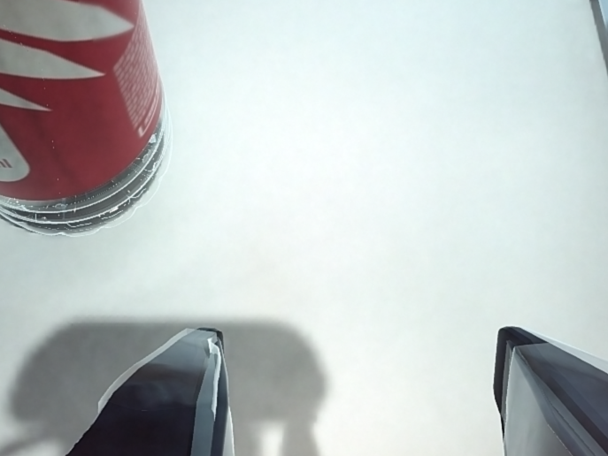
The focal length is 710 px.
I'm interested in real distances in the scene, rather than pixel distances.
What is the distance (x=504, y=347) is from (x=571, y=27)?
225 mm

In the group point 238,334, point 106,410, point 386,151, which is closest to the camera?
point 106,410

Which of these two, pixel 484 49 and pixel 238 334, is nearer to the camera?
pixel 238 334

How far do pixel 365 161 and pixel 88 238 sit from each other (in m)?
0.094

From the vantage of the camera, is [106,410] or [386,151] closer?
[106,410]

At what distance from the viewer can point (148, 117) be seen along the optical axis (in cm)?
18.9

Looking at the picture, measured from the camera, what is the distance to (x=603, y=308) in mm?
227

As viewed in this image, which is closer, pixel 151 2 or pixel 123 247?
pixel 123 247

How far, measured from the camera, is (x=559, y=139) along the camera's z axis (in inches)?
9.73

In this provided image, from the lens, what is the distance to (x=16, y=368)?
0.686ft

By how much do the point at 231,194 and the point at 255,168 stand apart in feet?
0.041

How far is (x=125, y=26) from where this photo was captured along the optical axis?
0.505 feet

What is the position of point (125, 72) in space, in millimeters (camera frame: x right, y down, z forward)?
(-41, -36, 163)

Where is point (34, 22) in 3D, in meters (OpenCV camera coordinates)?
(-0.049, -0.037, 0.127)

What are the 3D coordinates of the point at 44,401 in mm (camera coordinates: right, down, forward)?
(-76, 51, 206)

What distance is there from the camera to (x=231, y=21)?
25.6 centimetres

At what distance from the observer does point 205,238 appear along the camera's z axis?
22.7 cm

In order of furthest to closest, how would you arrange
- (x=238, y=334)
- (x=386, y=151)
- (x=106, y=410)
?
(x=386, y=151), (x=238, y=334), (x=106, y=410)

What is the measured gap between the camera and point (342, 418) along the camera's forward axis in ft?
0.689

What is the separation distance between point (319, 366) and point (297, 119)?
8.5 cm

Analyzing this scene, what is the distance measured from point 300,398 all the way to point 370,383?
22 mm

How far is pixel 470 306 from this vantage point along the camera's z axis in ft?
0.736

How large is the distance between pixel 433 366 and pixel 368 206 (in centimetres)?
5.6
